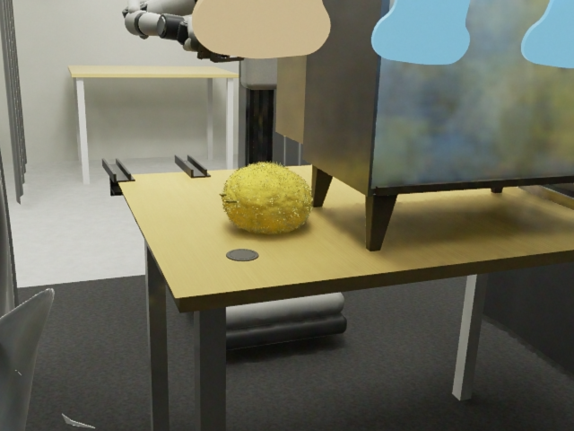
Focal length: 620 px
Range to pixel (402, 231) (m)?
1.120
Tell me the depth offset from pixel (569, 82) to pixel (317, 206). Use m.
0.190
Is distance camera to the fuzzy yellow ball at (282, 198) smaller than 0.8 m?
no
For this image, is the camera closer to pixel (476, 367) or not, when compared with pixel (388, 72)?
no
Tell me the distance between the camera and pixel (450, 79). Use m.
0.972
How far apart, point to point, are pixel (450, 79) and the fuzzy yellow ball at (282, 198) (m)?
0.330
Give me the range from the camera to pixel (207, 224). Use m.
1.123
How far is pixel (388, 72) away from pixel (476, 367) (m)?
1.444
